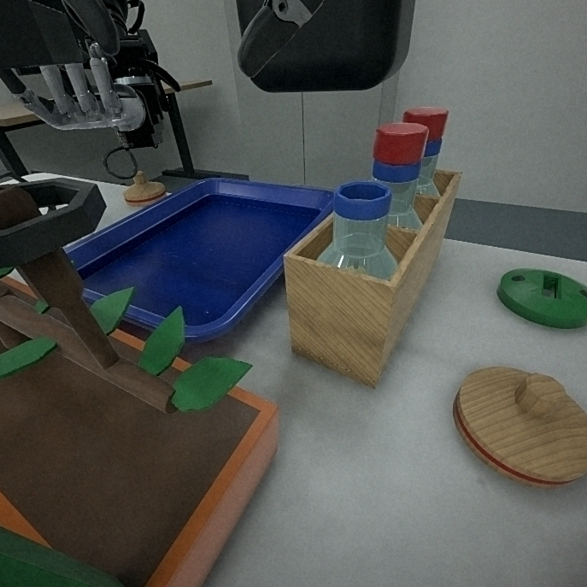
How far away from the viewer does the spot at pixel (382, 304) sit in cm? 15.6 centimetres.
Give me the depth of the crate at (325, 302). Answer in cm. 17.7 centimetres.
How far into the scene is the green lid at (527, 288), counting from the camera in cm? 24.4 centimetres.
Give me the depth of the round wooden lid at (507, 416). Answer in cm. 15.7 centimetres.
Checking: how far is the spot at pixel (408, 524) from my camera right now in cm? 14.2 centimetres.
